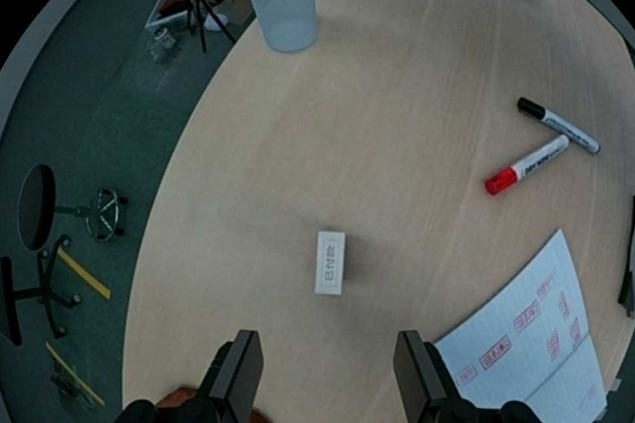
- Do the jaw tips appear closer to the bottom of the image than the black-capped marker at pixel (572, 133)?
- yes
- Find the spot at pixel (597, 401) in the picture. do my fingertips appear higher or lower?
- higher
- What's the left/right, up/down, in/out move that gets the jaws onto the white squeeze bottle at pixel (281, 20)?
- 4.0 cm to the left / 19.8 cm up / 13.3 cm forward
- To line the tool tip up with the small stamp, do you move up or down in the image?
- up
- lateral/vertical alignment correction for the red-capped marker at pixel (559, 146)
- 24.3 cm to the right / 11.2 cm up
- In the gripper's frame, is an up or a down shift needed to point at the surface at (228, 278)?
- down
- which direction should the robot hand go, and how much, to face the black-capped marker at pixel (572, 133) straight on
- 28.1 cm to the right / 13.5 cm up
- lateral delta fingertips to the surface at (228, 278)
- 8.6 cm to the left
